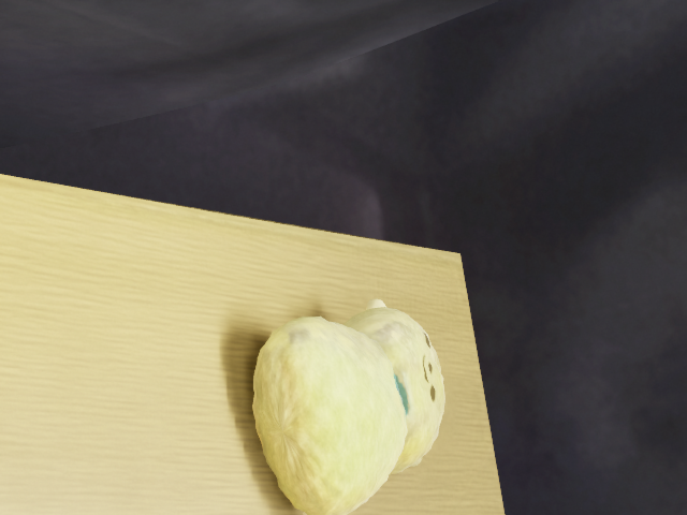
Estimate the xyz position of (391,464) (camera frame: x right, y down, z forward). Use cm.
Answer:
(3.5, 15.0, 187.2)

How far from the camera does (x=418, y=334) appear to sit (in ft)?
6.35

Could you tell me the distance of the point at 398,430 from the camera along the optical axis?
1.87 m

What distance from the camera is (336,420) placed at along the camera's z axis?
6.017 feet

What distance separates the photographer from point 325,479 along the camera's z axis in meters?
1.84

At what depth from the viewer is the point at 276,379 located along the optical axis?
1.84m

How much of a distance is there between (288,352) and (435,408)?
159 mm

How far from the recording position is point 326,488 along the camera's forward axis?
1.84 m

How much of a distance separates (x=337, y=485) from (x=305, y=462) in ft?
0.09

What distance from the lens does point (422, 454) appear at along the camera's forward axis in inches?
76.79

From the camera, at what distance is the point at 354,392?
1842 millimetres

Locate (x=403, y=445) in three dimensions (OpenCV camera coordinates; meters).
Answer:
(0.044, 0.138, 1.895)

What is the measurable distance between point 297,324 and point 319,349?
26mm

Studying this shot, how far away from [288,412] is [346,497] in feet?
0.25

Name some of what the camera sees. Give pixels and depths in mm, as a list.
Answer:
- yellow plush toy (367,418): 1846 mm
